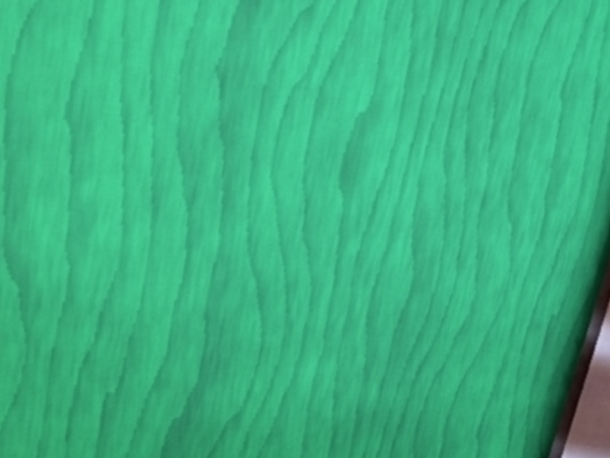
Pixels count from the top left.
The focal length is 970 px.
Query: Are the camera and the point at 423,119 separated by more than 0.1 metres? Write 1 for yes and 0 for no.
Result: 1
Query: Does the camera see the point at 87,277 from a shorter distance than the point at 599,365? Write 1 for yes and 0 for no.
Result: 1
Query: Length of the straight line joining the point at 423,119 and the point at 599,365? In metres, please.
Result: about 0.059 metres
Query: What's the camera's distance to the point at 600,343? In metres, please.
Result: about 0.175 metres
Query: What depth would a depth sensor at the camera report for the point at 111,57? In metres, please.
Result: about 0.139 metres
